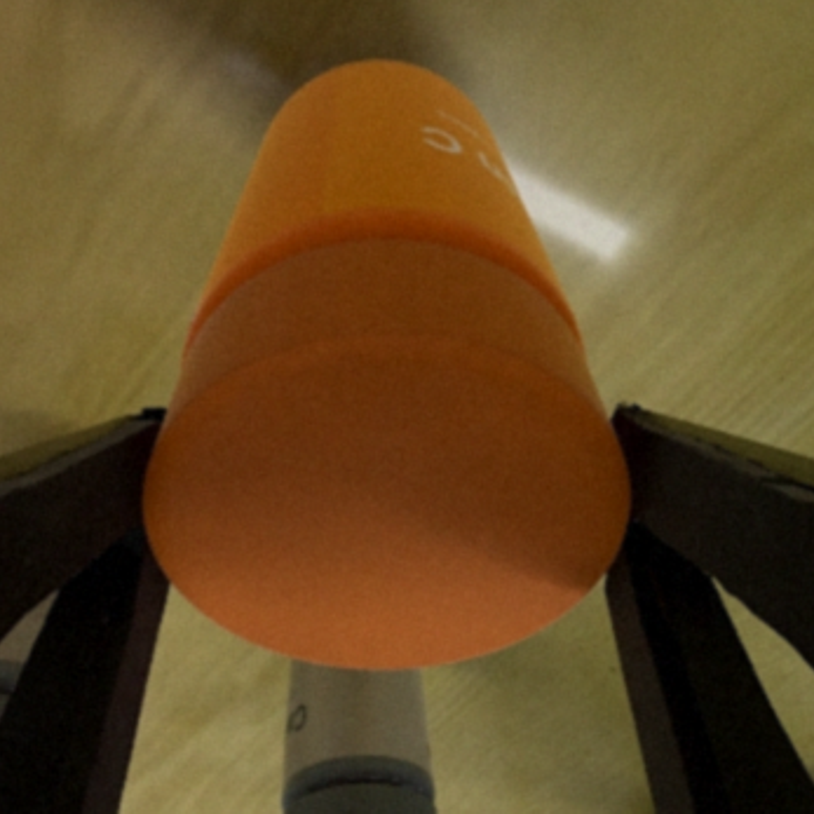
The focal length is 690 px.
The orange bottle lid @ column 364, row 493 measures 43 mm across.
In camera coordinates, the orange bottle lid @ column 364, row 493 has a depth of 66 mm.
